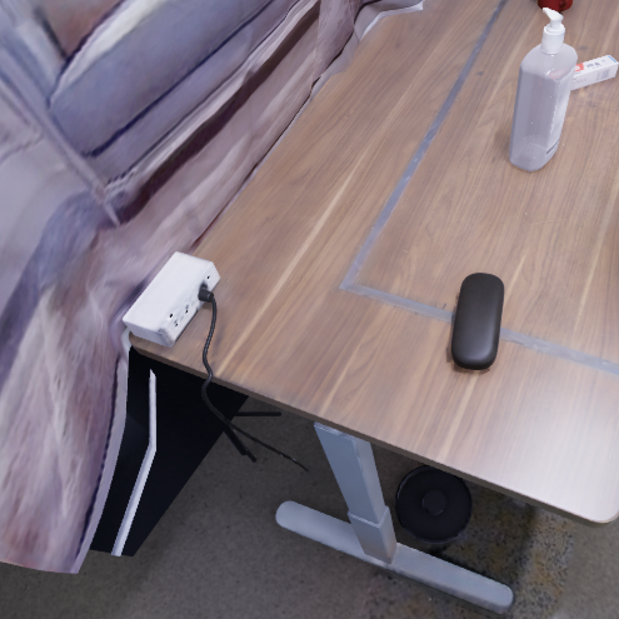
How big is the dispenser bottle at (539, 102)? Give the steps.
Real size ≈ 18.9 cm
Opposite edges: (525, 169), (550, 53)
Apparent size = √((550 − 525)² + (169 − 53)²) = 119 px
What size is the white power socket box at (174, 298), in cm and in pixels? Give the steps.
Real size ≈ 15.2 cm
Opposite edges: (143, 338), (206, 260)
Apparent size = √((206 − 143)² + (338 − 260)²) = 100 px
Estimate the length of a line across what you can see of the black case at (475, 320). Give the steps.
Real size ≈ 6.5 cm
Opposite edges: (455, 318), (501, 324)
Apparent size = √((501 − 455)² + (324 − 318)²) = 46 px
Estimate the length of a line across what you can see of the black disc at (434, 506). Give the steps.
Real size ≈ 20.6 cm
Opposite edges: (396, 492), (470, 520)
Apparent size = √((470 − 396)² + (520 − 492)²) = 79 px
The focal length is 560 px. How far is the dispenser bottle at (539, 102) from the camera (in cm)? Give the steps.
Depth = focal length × real size / apparent size = 560 × 18.9 / 119 = 88.9 cm
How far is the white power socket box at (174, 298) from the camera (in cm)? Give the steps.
Depth = focal length × real size / apparent size = 560 × 15.2 / 100 = 85.1 cm
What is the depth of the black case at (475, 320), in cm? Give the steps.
Depth = focal length × real size / apparent size = 560 × 6.5 / 46 = 79.1 cm
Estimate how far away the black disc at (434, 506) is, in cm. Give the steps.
Depth = focal length × real size / apparent size = 560 × 20.6 / 79 = 146.0 cm
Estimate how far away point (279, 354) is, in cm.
81.4
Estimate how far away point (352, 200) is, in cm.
98.1
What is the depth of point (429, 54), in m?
1.217
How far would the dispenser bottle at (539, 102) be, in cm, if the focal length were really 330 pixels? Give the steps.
Depth = focal length × real size / apparent size = 330 × 18.9 / 119 = 52.4 cm
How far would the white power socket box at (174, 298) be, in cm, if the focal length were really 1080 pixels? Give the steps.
Depth = focal length × real size / apparent size = 1080 × 15.2 / 100 = 164.2 cm
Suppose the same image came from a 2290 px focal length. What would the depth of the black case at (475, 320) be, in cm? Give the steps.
Depth = focal length × real size / apparent size = 2290 × 6.5 / 46 = 323.6 cm
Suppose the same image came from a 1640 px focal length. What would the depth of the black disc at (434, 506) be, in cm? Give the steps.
Depth = focal length × real size / apparent size = 1640 × 20.6 / 79 = 427.6 cm
